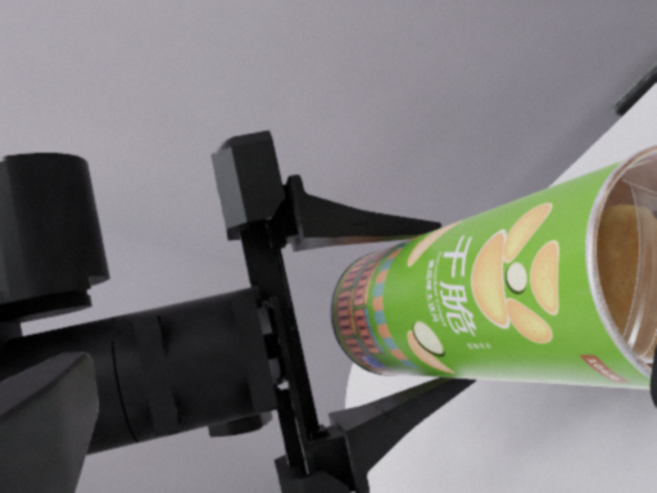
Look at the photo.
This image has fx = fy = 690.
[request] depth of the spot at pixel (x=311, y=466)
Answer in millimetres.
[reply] about 292 mm
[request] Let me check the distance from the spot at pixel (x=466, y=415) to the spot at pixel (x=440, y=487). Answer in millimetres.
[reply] about 52 mm
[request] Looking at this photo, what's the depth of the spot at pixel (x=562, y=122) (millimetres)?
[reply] about 847 mm
